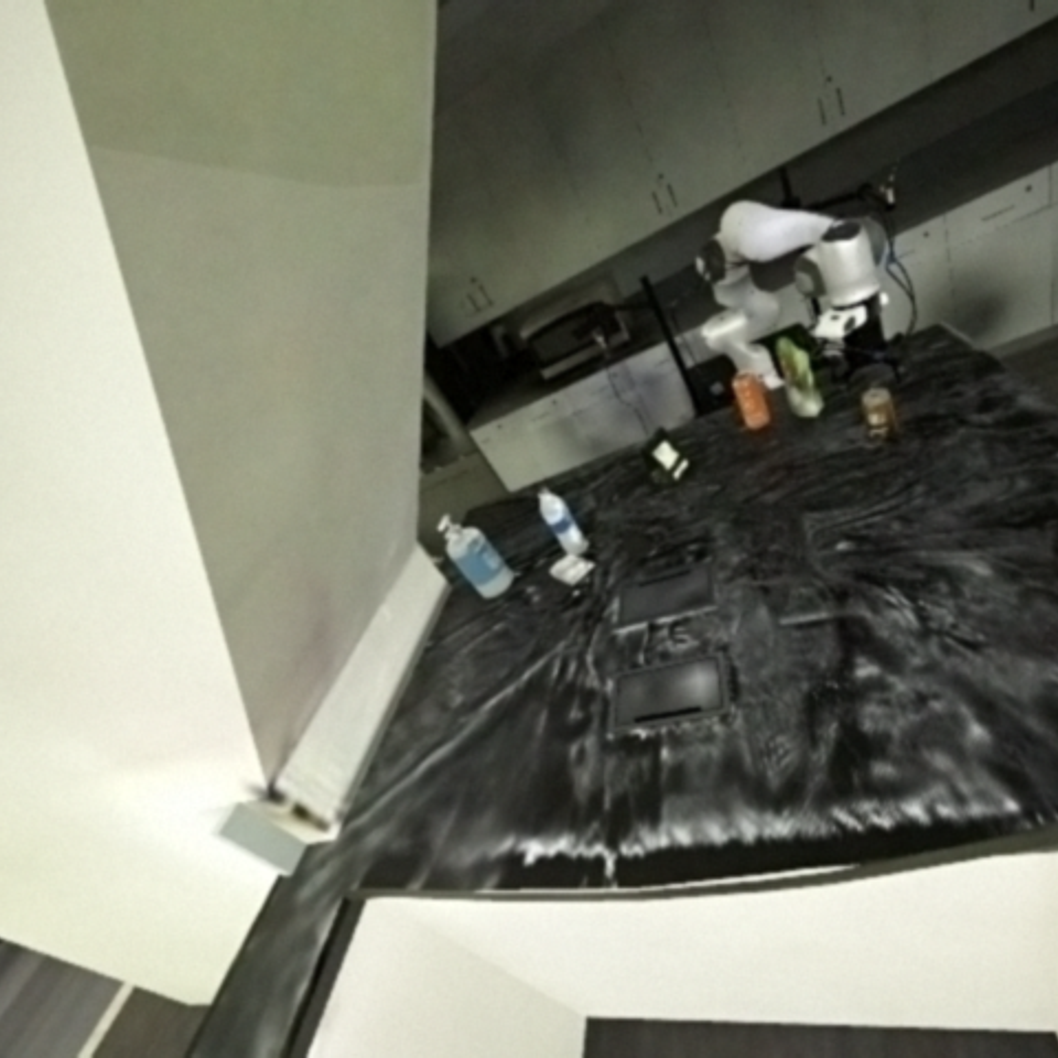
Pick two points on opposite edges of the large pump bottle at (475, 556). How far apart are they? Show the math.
Physical size ~ 26.3 cm
Edge pixels: (443, 515), (502, 591)
Size in the image = sqrt((502 - 443)**2 + (591 - 515)**2) = 96 px
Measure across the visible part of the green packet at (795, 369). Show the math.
Physical size ~ 21.7 cm
Edge pixels: (786, 337), (810, 416)
Size in the image = sqrt((810 - 786)**2 + (416 - 337)**2) = 83 px
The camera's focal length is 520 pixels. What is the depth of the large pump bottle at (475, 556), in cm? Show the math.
Distance from the camera = focal length * physical size / size in the image = 520 * 26.3 / 96 = 142.5 cm
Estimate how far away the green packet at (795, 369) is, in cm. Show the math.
Distance from the camera = focal length * physical size / size in the image = 520 * 21.7 / 83 = 136.0 cm
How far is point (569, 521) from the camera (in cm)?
138.1
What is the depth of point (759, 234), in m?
1.210
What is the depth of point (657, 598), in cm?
114.4
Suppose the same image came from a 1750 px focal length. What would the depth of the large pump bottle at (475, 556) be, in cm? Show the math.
Distance from the camera = focal length * physical size / size in the image = 1750 * 26.3 / 96 = 479.4 cm
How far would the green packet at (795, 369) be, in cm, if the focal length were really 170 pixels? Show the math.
Distance from the camera = focal length * physical size / size in the image = 170 * 21.7 / 83 = 44.4 cm
